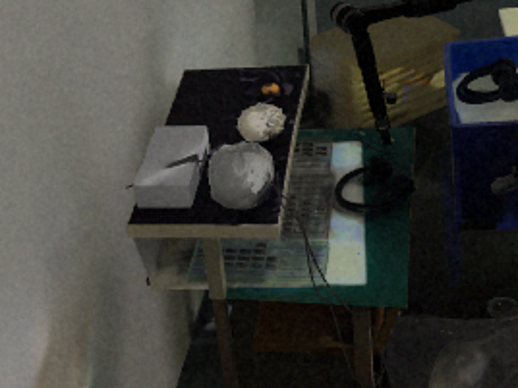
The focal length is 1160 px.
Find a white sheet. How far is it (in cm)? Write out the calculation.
Location: (348, 263)
Edges: (328, 241), (365, 241)
Size in pixels = 365 − 328 = 37 px
True size ≈ 8.7 cm
Depth = focal length × true size ÷ size in pixels = 1160 × 8.7 ÷ 37 = 272.8 cm
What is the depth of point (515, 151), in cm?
320.5
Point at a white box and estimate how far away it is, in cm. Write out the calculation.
Location: (176, 170)
Edges: (141, 166), (202, 166)
Size in pixels = 202 − 141 = 61 px
True size ≈ 14.4 cm
Depth = focal length × true size ÷ size in pixels = 1160 × 14.4 ÷ 61 = 273.8 cm
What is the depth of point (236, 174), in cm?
258.9
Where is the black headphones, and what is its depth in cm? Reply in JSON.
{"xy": [374, 168], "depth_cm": 294.6}
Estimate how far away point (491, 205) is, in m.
3.318
